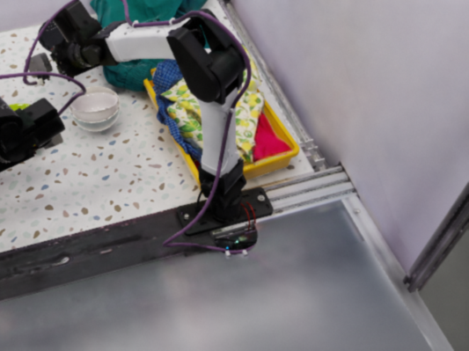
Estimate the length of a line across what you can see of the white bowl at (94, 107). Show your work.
Real size ≈ 10.7 cm
Edge pixels: (70, 107), (116, 107)
Size in the image = 116 − 70 = 46 px
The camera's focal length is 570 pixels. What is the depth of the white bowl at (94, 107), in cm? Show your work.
Depth = focal length × real size / size in the image = 570 × 10.7 / 46 = 132.6 cm
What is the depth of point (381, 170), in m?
1.147
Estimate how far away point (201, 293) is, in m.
1.110
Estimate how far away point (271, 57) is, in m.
1.539
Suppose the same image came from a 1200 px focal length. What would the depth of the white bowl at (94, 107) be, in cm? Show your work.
Depth = focal length × real size / size in the image = 1200 × 10.7 / 46 = 279.1 cm
